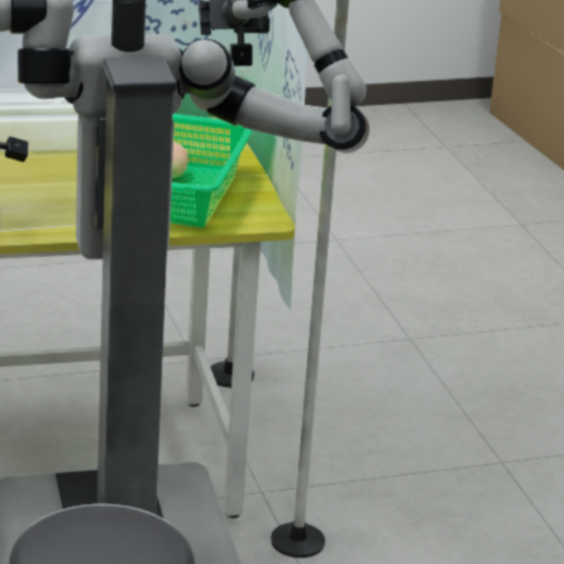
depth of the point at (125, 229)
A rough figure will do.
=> 3.1 meters
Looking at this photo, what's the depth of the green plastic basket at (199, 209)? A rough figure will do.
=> 3.6 meters
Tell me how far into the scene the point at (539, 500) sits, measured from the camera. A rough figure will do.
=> 4.1 meters
